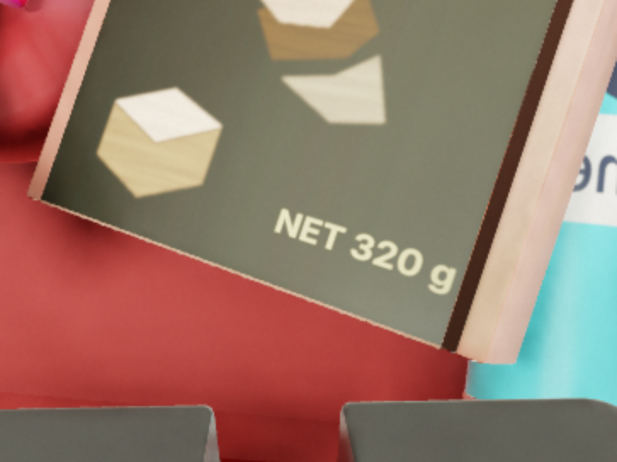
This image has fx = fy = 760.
what depth is pixel <568, 165> at
Answer:
Depth: 21.2 centimeters.
How much more remote from the camera is pixel <293, 416> than pixel <430, 262>?
Answer:
Roughly 11.0 centimeters farther from the camera.
i need the depth for pixel <213, 92>
Answer:
Around 21.8 centimeters.
How far is pixel <408, 141> from me, looking through this camera?
Answer:
Maybe 19.5 centimeters.
